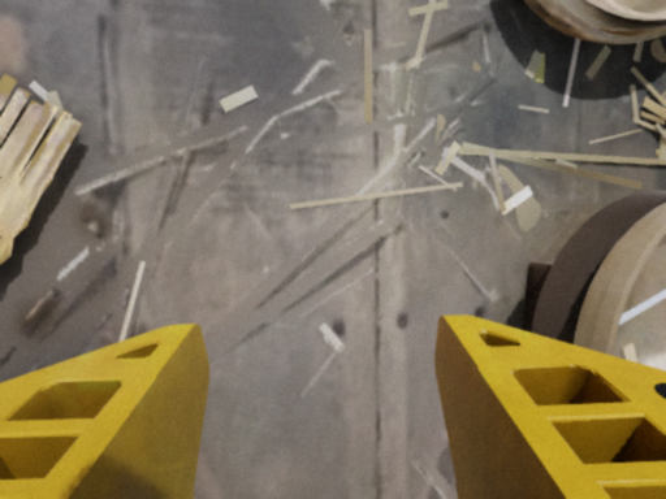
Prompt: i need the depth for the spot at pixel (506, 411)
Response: Approximately 6.2 cm.

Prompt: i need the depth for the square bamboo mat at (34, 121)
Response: Approximately 22.3 cm.

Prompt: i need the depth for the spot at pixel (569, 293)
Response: Approximately 24.6 cm.

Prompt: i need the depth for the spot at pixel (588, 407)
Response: Approximately 6.2 cm.

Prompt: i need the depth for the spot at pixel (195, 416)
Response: Approximately 9.2 cm.

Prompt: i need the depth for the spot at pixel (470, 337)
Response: Approximately 8.2 cm.

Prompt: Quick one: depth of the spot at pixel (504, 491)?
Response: Its depth is about 6.5 cm.

